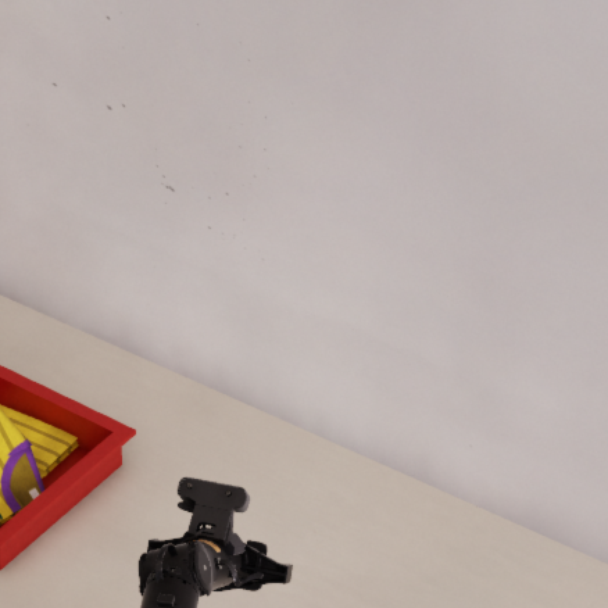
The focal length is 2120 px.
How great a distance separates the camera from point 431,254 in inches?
106.06

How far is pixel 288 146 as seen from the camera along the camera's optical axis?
2737 mm

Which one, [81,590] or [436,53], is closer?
[436,53]

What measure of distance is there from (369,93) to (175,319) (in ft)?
1.829

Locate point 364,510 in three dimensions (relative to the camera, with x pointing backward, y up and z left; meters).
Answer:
(-2.852, -0.278, -0.082)

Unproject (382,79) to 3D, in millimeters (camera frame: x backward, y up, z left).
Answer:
(-2598, 273, -95)

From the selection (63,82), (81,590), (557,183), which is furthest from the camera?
(63,82)

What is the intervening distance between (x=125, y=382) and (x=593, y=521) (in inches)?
28.24

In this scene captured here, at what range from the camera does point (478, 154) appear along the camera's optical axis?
8.443ft

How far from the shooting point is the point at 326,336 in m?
2.870

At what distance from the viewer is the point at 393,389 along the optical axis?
284.9cm

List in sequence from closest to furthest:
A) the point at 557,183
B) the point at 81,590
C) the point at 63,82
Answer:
the point at 557,183 < the point at 81,590 < the point at 63,82

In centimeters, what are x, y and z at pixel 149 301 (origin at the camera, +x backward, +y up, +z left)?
(-303.4, 0.3, 22.2)

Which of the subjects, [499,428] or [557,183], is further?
[499,428]

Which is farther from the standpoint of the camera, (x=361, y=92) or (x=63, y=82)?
(x=63, y=82)

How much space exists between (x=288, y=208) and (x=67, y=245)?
428 mm

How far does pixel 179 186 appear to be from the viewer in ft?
9.460

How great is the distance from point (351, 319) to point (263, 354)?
184mm

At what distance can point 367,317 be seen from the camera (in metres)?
2.810

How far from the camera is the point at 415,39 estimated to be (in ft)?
8.333

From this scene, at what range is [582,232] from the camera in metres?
2.545

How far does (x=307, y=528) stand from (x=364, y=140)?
53.2 cm

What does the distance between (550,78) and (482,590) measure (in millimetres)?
690
